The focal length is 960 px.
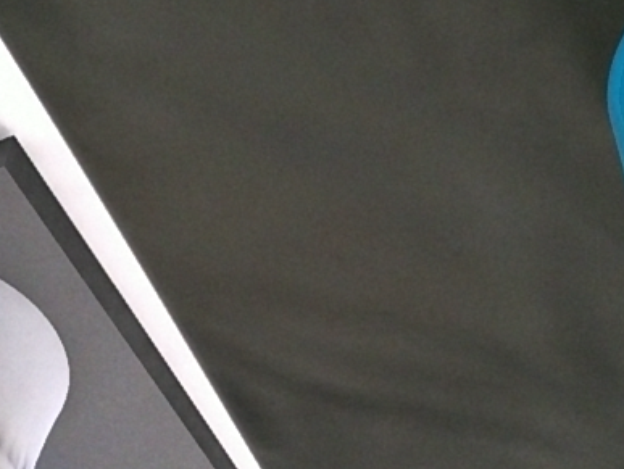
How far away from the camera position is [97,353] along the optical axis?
431 millimetres

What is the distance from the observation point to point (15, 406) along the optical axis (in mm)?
384

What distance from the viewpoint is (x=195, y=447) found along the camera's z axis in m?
0.48

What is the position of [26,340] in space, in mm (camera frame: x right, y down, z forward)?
(-122, 45, 401)

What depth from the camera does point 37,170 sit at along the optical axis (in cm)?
39.3

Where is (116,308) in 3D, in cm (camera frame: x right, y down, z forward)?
(-8.8, 3.4, 42.9)

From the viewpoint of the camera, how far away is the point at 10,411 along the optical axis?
38.0 cm

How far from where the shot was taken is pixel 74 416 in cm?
45.6

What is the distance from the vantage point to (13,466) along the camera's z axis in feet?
1.23

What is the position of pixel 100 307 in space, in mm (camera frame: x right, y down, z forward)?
(-92, 32, 413)

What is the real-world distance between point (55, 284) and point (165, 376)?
0.275 feet

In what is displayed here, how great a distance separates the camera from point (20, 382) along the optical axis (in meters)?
0.39

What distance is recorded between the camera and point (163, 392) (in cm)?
45.2
